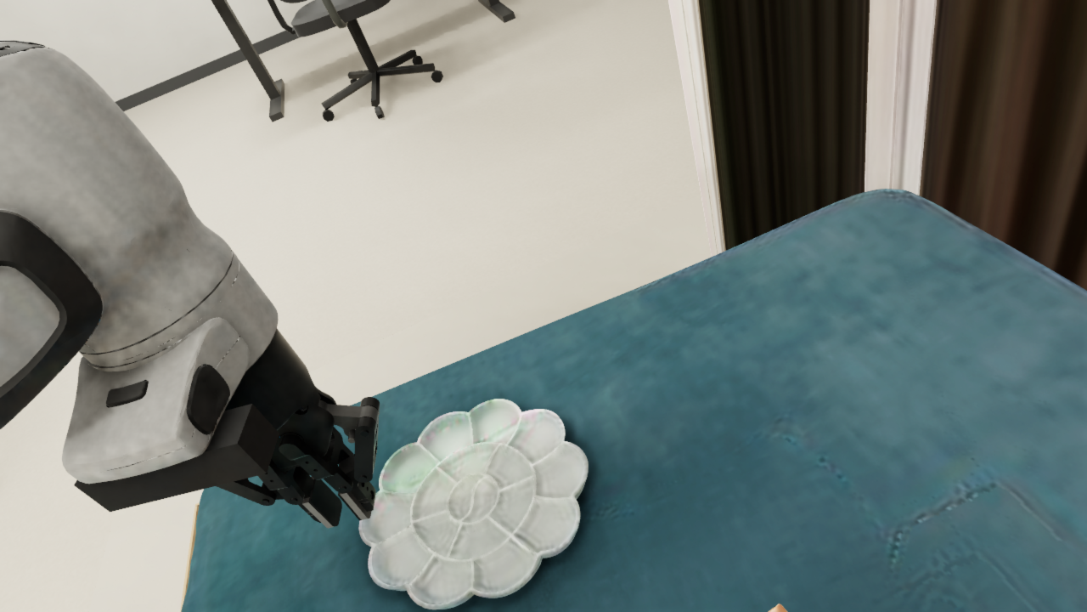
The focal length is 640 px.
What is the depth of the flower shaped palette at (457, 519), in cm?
45.8
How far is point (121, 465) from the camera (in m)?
0.293
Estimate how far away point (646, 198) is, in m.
1.924
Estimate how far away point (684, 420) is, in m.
0.484
